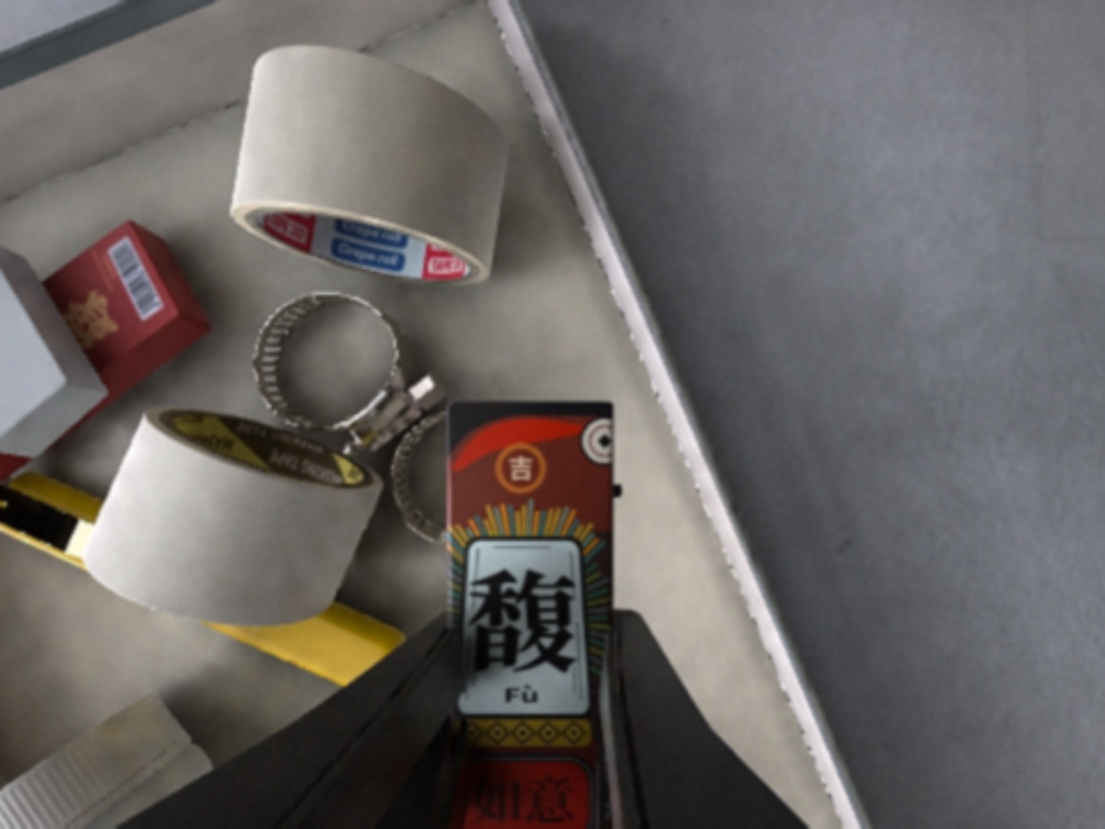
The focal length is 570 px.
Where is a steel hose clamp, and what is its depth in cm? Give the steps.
Pixel: (369, 434)
Opposite edges: (285, 303), (391, 437)
Size in the image = sqrt((391 - 285)**2 + (437 - 303)**2) = 171 px
Actual size ~ 4.3 cm
Distance from the camera = focal length * actual size / size in the image = 570 * 4.3 / 171 = 14.3 cm
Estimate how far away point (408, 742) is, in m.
0.06
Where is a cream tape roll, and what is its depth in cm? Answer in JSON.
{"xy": [413, 153], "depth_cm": 10.9}
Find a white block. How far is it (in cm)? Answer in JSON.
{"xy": [31, 376], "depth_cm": 12.7}
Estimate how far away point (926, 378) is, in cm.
16.4
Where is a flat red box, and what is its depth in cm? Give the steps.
Pixel: (134, 309)
Opposite edges: (56, 271), (137, 384)
Size in the image = sqrt((137 - 56)**2 + (384 - 271)**2) = 139 px
Actual size ~ 3.5 cm
Distance from the camera = focal length * actual size / size in the image = 570 * 3.5 / 139 = 14.4 cm
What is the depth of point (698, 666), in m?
0.16
